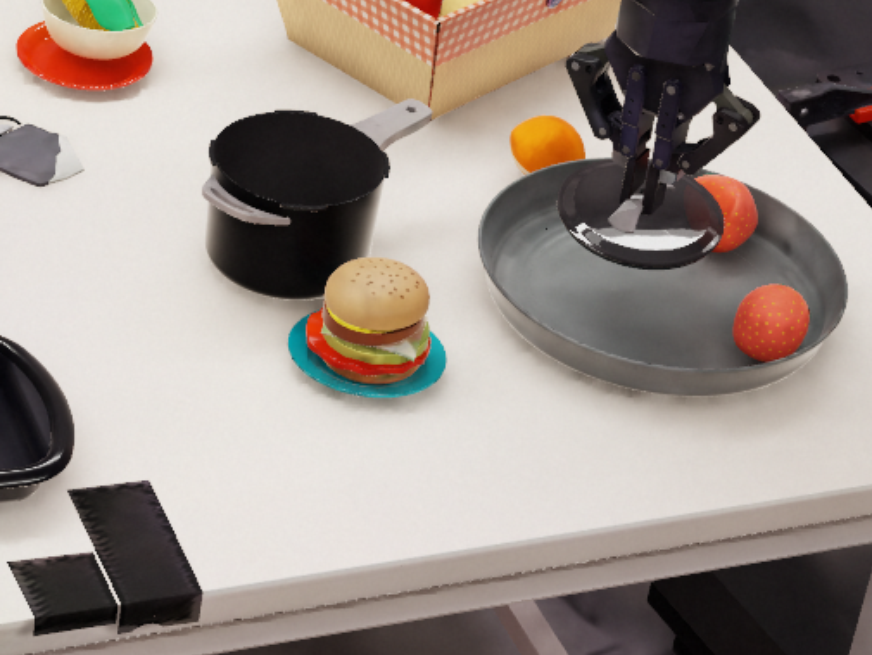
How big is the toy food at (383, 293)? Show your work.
Physical size ≈ 6.6 cm
Endpoints: (324, 293), (429, 293)
Size in the image = 429 - 324 = 105 px
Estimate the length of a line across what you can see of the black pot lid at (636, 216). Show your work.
Physical size ≈ 11.0 cm
Endpoints: (557, 200), (723, 234)
Size in the image = √((723 - 557)² + (234 - 200)²) = 169 px
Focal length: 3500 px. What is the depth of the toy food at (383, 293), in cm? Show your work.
Depth = focal length × physical size / size in the image = 3500 × 6.6 / 105 = 220.0 cm
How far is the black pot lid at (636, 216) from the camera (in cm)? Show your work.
Depth = focal length × physical size / size in the image = 3500 × 11.0 / 169 = 227.8 cm
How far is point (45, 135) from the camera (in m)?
2.384
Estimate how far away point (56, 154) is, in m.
2.367
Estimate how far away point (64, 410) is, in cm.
208.2
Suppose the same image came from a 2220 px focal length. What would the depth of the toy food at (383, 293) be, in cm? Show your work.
Depth = focal length × physical size / size in the image = 2220 × 6.6 / 105 = 139.5 cm
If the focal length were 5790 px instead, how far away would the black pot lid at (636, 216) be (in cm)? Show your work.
Depth = focal length × physical size / size in the image = 5790 × 11.0 / 169 = 376.9 cm
